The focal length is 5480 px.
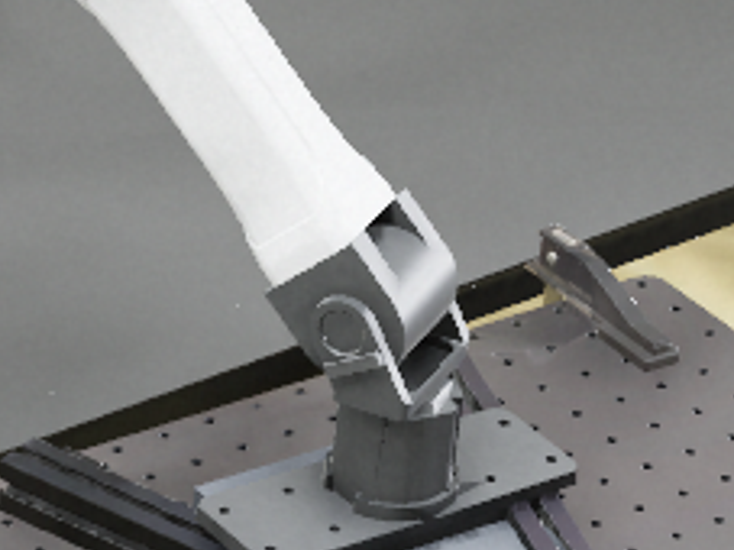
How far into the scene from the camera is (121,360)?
300.1cm

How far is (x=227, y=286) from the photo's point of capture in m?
3.08

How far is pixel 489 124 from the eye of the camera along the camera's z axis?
3282mm

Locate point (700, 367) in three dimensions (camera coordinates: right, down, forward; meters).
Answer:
(0.183, 0.051, 3.016)

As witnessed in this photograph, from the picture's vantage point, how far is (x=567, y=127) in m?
3.29

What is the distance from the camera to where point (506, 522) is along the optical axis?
2817 mm

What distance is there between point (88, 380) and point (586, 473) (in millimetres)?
281

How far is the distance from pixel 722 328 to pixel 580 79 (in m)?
0.33

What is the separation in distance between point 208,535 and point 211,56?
25.1 cm

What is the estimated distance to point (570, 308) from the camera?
3058 millimetres

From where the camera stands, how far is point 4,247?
309.6 centimetres

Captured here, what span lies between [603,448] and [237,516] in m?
0.26

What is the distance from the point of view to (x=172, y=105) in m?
2.73

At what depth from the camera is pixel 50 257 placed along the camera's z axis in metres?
3.09

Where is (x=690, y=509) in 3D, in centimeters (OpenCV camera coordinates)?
(17.0, 12.3, 289.0)

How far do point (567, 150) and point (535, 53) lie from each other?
123 millimetres

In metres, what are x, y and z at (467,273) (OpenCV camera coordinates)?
(0.057, -0.001, 3.123)
